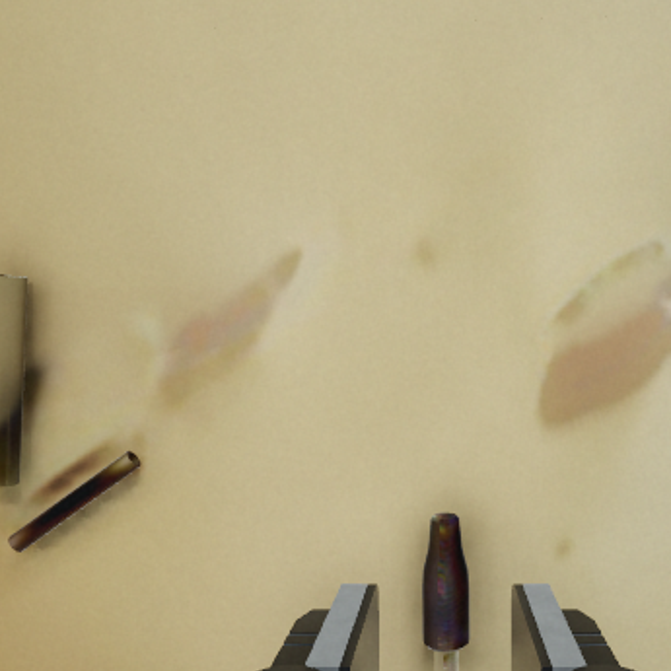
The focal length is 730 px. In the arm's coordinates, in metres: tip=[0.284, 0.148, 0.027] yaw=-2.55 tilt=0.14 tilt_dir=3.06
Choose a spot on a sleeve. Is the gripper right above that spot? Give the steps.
Sleeve: pixel (6, 403)
Going straight down, the gripper lands at: (434, 594)
Offset right in the image ~ -0.085 m
Offset up in the image ~ 0.042 m
Image right, in the arm's axes = (cos(yaw), sin(yaw)) = (cos(-2.55), sin(-2.55)) = (-0.830, -0.558)
Image up, in the arm's axes = (-sin(yaw), cos(yaw)) = (0.558, -0.830)
Move = offset right * image right + offset up * image up = -0.085 * (-0.830, -0.558) + 0.042 * (0.558, -0.830) = (0.094, 0.013) m
Goal = tip + move = (0.284, 0.148) + (0.094, 0.013) = (0.378, 0.161) m
Distance to move = sqrt(0.094**2 + 0.013**2) = 0.095 m
Lined up (within 0.02 m)? 0.095 >= 0.02, so no
